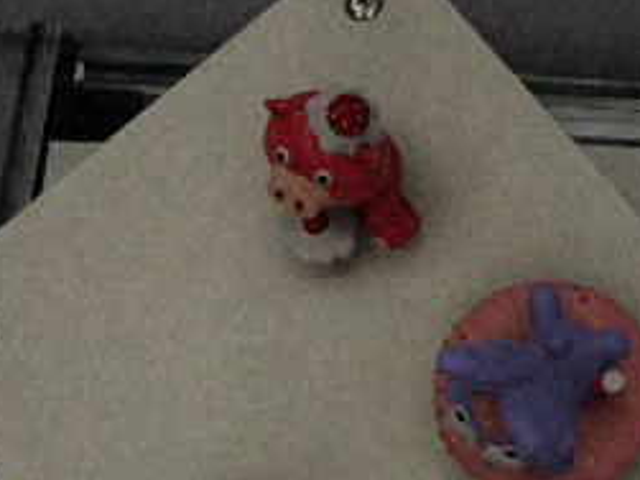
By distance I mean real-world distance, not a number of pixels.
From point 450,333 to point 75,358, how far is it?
11.8 centimetres

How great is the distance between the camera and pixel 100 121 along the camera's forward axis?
3.065ft

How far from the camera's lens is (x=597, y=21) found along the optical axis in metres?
0.82

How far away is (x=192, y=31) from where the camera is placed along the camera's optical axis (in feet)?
3.04

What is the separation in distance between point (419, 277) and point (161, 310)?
3.18 inches

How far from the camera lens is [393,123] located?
19.88 inches

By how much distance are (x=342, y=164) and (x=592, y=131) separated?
1.426 ft

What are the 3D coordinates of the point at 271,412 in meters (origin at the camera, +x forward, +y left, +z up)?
(0.488, 0.014, -0.051)

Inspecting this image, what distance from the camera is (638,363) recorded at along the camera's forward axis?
17.70 inches

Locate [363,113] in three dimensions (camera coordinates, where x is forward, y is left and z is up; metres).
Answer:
(0.442, -0.012, 0.034)

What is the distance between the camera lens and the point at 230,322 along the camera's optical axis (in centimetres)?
50.0

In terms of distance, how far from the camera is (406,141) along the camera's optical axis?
0.50 m

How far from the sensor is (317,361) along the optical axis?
1.606ft

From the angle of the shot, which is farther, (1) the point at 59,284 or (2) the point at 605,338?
(1) the point at 59,284

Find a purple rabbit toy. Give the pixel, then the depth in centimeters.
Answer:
[541,386], 42.4 centimeters
